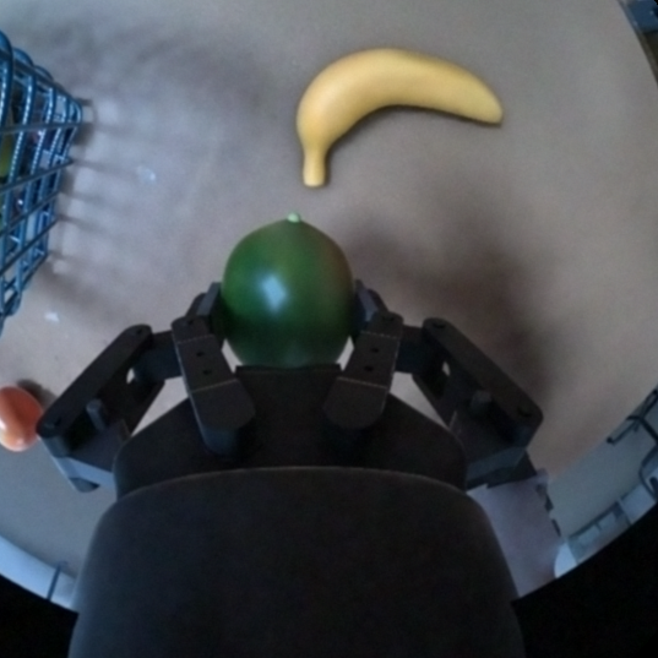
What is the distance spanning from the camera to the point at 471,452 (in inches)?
2.97

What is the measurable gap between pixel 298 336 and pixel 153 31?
9.33 inches

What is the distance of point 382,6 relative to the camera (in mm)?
154

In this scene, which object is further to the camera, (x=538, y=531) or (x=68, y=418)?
(x=538, y=531)

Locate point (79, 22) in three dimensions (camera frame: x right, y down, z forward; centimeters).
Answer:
(-18.0, -23.3, 11.8)

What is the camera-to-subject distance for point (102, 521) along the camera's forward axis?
0.107 feet

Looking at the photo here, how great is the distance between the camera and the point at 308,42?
6.50 inches

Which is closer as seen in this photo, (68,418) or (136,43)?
(68,418)

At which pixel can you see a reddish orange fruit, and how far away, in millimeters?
(18, 412), 234 millimeters

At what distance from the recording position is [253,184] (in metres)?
0.21

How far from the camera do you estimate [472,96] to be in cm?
16.9

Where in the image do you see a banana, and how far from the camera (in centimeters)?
(439, 88), 16.5 centimeters

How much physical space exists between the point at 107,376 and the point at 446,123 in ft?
0.85

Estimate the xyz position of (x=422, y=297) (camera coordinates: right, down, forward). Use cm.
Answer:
(7.9, -2.6, 27.4)

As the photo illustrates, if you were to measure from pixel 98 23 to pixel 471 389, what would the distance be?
1.050ft

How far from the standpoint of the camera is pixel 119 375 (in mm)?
85

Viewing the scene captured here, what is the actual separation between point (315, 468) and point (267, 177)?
21.7 centimetres

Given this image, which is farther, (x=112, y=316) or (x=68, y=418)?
(x=112, y=316)

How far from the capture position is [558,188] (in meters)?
0.24
